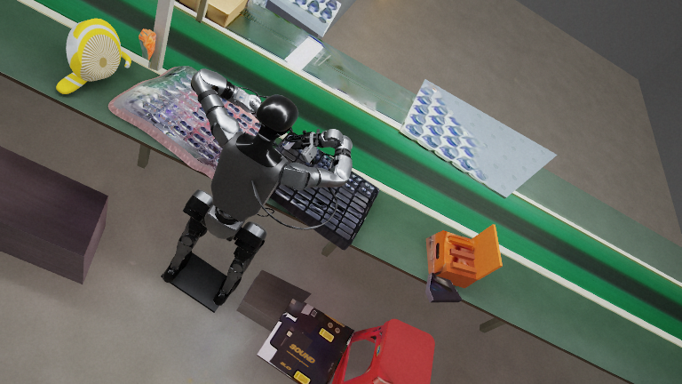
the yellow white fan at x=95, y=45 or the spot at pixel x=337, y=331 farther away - the spot at pixel x=337, y=331
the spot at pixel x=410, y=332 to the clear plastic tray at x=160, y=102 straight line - 1.46 m
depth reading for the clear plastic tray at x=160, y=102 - 1.83 m
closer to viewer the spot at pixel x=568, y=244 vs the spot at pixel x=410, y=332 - the spot at pixel x=410, y=332
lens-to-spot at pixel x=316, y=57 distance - 2.48 m
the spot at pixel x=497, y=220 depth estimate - 2.42 m
